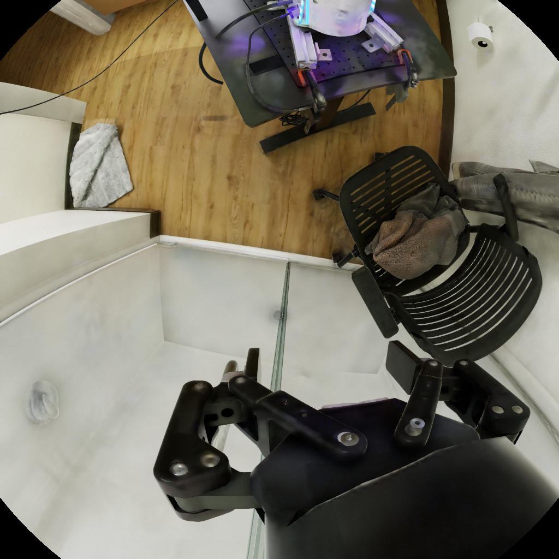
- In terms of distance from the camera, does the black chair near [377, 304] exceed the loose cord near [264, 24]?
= yes
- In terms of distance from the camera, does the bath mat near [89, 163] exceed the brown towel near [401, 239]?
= yes
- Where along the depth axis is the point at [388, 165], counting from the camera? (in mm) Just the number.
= 694
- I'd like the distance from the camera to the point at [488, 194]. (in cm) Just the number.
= 53
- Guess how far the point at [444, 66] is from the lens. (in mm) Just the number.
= 353
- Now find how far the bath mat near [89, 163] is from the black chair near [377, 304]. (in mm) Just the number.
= 1736
